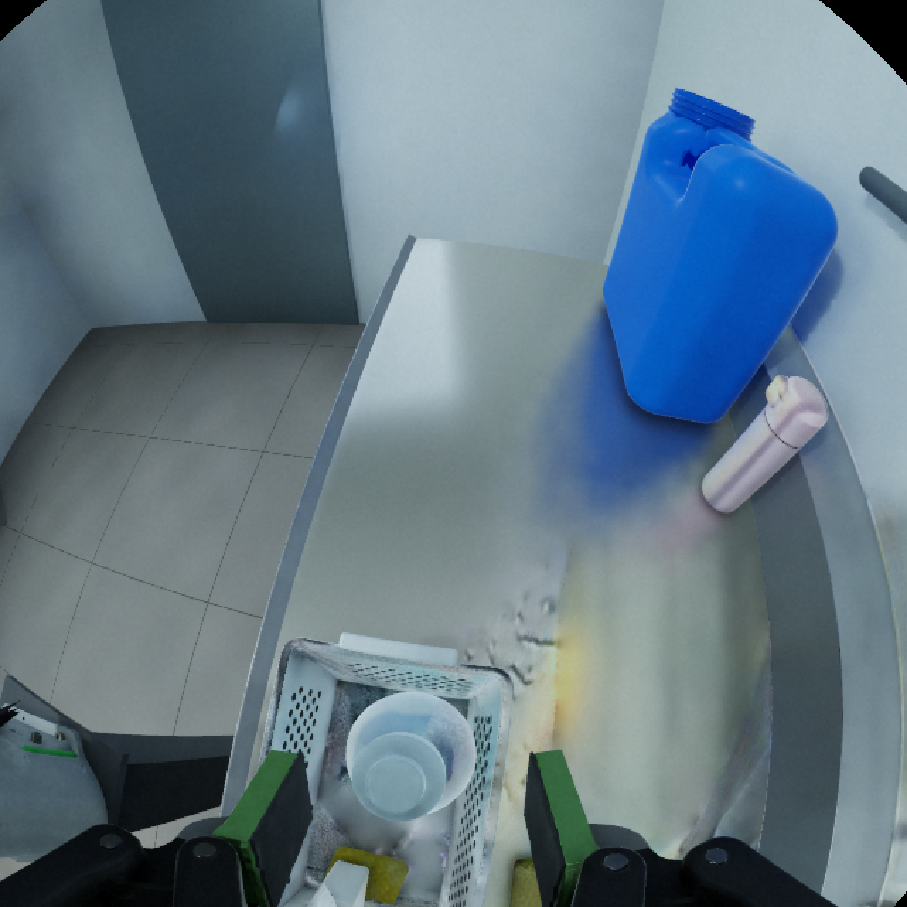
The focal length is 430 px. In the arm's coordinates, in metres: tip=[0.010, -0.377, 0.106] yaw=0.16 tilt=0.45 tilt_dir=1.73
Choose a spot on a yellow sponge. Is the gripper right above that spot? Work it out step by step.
Yellow sponge: pixel (388, 869)
Spot straight below the gripper: (418, 776)
Gap right in the image ≈ -0.033 m
Gap up in the image ≈ -0.127 m
Image right, in the arm's axes = (cos(yaw), sin(yaw)) = (cos(0.16), sin(0.16)) = (0.987, 0.159)
Image up, in the arm's axes = (-sin(yaw), cos(yaw)) = (-0.159, 0.987)
Move = gap right · image right + gap up · image up = -0.033 · (0.987, 0.159) + (-0.127) · (-0.159, 0.987) = (-0.012, -0.131) m
Target = tip + move = (0.010, -0.377) + (-0.012, -0.131) = (-0.002, -0.508) m
Distance to move = √((-0.012)² + (-0.131)²) = 0.132 m
Lined up (within 0.02 m)? 0.132 ≥ 0.02, so no
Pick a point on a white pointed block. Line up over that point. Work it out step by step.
White pointed block: pixel (347, 892)
Spot straight below the gripper: (418, 776)
Gap right in the image ≈ -0.059 m
Gap up in the image ≈ -0.132 m
Image right, in the arm's axes = (cos(yaw), sin(yaw)) = (cos(0.16), sin(0.16)) = (0.987, 0.159)
Image up, in the arm's axes = (-sin(yaw), cos(yaw)) = (-0.159, 0.987)
Move = gap right · image right + gap up · image up = -0.059 · (0.987, 0.159) + (-0.132) · (-0.159, 0.987) = (-0.037, -0.140) m
Target = tip + move = (0.010, -0.377) + (-0.037, -0.140) = (-0.027, -0.517) m
Distance to move = √((-0.037)² + (-0.140)²) = 0.145 m
Lined up already (within 0.02 m)? 0.145 ≥ 0.02, so no
